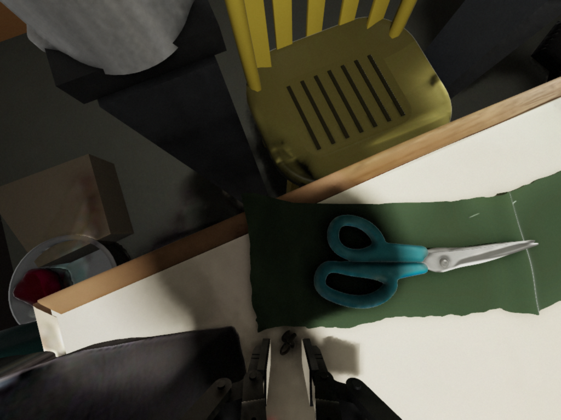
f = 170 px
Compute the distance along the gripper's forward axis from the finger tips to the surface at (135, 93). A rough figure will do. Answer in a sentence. The axial distance from the jaws to the surface at (135, 93) is 2 centimeters.
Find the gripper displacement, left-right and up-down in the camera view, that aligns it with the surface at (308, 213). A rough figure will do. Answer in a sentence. The horizontal and vertical correction to target the surface at (308, 213) is 2 centimeters to the right and 12 centimeters up.
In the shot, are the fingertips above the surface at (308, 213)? No.
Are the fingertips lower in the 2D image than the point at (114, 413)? No.
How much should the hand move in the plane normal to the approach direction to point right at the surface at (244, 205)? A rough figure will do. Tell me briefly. It's 4 centimeters to the left and 13 centimeters up.
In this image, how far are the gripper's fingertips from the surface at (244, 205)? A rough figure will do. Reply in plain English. Straight-line range from the fingertips to the surface at (244, 205): 14 centimeters.
